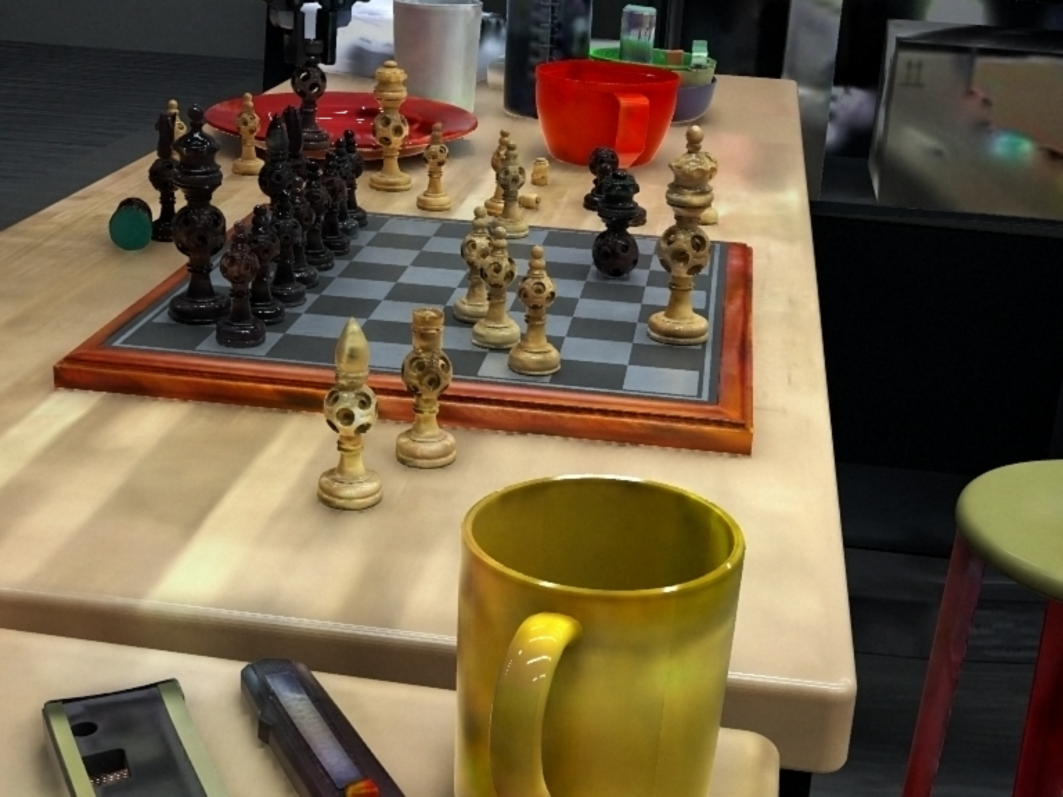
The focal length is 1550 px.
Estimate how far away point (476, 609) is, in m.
0.460
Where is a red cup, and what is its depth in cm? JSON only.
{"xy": [636, 121], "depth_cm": 138.0}
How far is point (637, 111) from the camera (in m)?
1.377
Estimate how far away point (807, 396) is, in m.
0.891
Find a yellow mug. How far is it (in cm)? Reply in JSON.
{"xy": [577, 612], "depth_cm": 43.7}
